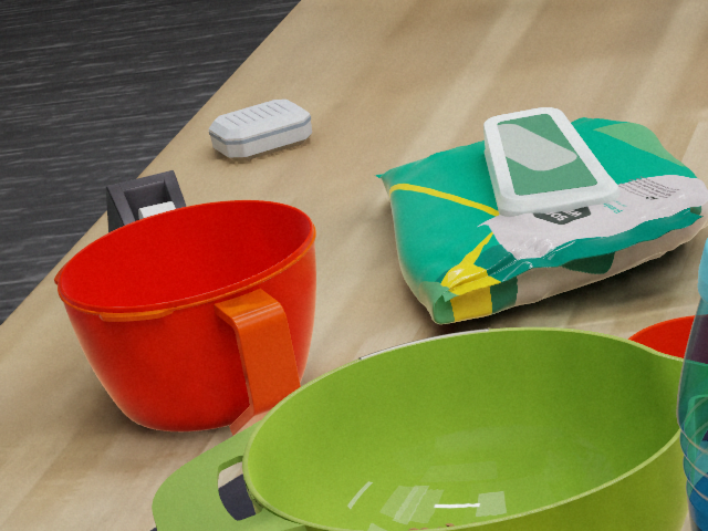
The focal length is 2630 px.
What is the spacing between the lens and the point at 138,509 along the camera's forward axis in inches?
49.91

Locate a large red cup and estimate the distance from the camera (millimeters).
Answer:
(241, 328), 1271 millimeters

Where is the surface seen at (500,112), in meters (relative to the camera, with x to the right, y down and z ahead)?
(0.097, -0.101, 1.734)

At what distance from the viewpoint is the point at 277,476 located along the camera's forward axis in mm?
1127

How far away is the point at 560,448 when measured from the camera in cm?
116.9

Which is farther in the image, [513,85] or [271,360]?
[513,85]

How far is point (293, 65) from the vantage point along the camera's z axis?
190.6 cm

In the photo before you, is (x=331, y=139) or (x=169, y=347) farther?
(x=331, y=139)

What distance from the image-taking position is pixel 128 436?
1.349 metres

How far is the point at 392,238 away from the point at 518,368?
38.9cm

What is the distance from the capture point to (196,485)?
3.585ft

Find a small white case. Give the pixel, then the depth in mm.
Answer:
(247, 124), 1722 mm

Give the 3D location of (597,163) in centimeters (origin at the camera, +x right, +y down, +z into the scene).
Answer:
(13.7, -5.7, 147.4)

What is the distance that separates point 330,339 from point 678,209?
201mm

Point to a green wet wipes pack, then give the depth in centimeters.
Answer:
(459, 256), 141.3 centimeters

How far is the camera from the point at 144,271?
141.5cm

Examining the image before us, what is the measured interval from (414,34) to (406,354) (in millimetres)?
790

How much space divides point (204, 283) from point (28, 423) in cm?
12.2

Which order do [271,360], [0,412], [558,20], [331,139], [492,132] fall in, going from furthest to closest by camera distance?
[558,20], [331,139], [492,132], [0,412], [271,360]

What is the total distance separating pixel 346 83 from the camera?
6.058 ft
